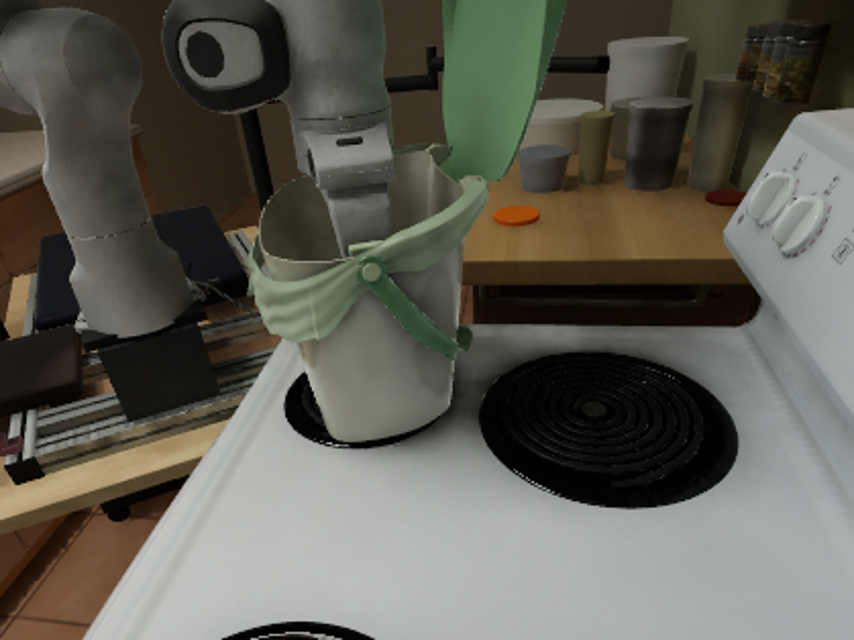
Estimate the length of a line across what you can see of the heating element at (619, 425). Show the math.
True size ≈ 19.6 cm
Edge pixels: (507, 387), (696, 451)
Size in pixels = √((696 - 507)² + (451 - 387)²) = 200 px
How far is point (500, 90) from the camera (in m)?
0.516
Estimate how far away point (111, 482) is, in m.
0.844
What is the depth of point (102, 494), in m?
0.843
